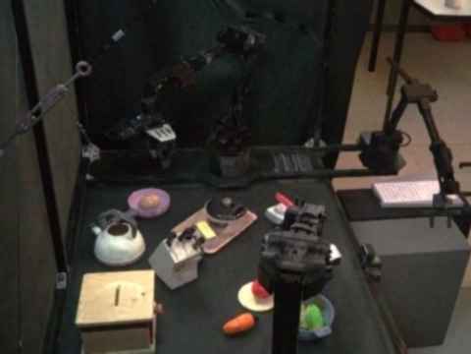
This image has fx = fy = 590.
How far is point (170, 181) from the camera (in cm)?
179.7
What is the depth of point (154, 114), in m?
1.53
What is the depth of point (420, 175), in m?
2.44
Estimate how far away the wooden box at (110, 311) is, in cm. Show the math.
True size ≈ 17.1 cm
Opposite edges: (77, 311), (161, 311)
Size in pixels = 161 − 77 = 84 px
Distance from the camera = focal length × true size ÷ size in pixels = 590 × 17.1 ÷ 84 = 120.1 cm
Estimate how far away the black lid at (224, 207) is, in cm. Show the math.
True size ≈ 11.3 cm
Opposite edges: (205, 207), (247, 207)
Size in pixels = 247 − 205 = 42 px
Distance from the camera = focal length × true size ÷ size in pixels = 590 × 11.3 ÷ 42 = 158.7 cm
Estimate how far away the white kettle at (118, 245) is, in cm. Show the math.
True size ≈ 14.2 cm
Opposite edges: (109, 210), (124, 265)
Size in pixels = √((124 − 109)² + (265 − 210)²) = 57 px
Distance from the camera = focal length × true size ÷ size in pixels = 590 × 14.2 ÷ 57 = 147.0 cm
